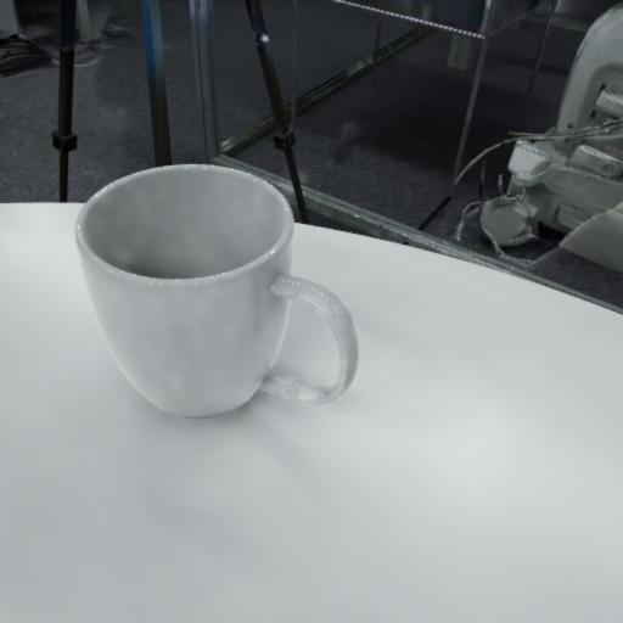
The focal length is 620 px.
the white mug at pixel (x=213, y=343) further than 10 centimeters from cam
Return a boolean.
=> True
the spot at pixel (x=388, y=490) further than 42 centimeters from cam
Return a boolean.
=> False
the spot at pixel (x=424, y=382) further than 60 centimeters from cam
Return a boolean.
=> False
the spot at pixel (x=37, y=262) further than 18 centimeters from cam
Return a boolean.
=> True
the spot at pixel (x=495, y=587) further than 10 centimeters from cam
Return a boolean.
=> True
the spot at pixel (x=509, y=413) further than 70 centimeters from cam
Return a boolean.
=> False
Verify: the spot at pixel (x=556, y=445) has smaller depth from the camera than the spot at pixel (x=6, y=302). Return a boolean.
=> True
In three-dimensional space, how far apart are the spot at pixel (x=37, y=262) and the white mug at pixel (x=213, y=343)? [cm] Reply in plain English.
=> My estimate is 19.6 centimeters.
